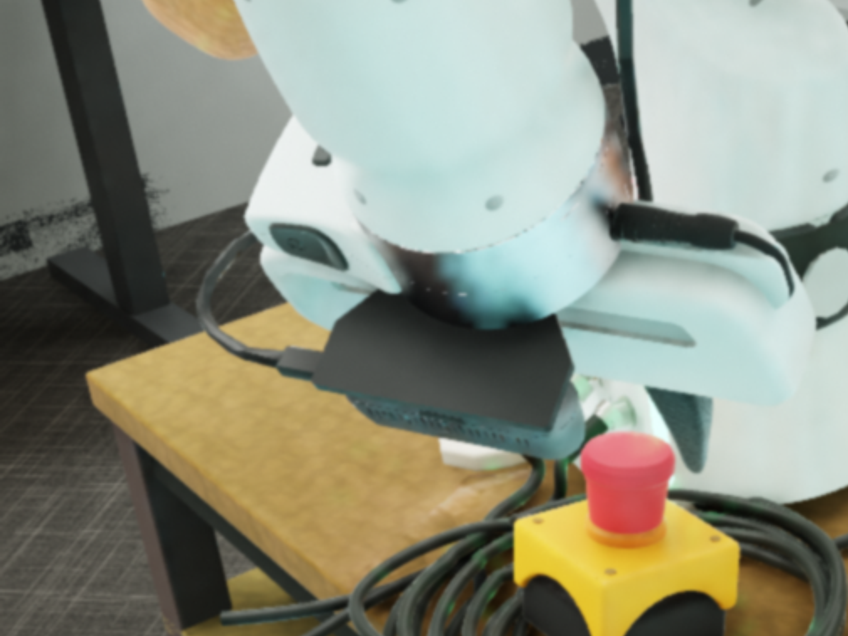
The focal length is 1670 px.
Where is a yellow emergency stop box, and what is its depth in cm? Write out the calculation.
Position in the image: (627, 547)
Edges: (532, 625), (692, 515)
Span in pixels = √((692 − 532)² + (625 − 515)²) = 194 px
Physical span ≈ 8.9 cm
Depth = focal length × physical span / span in pixels = 1670 × 8.9 / 194 = 76.6 cm
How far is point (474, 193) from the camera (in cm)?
49.0
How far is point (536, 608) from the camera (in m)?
0.77
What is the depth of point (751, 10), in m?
0.75
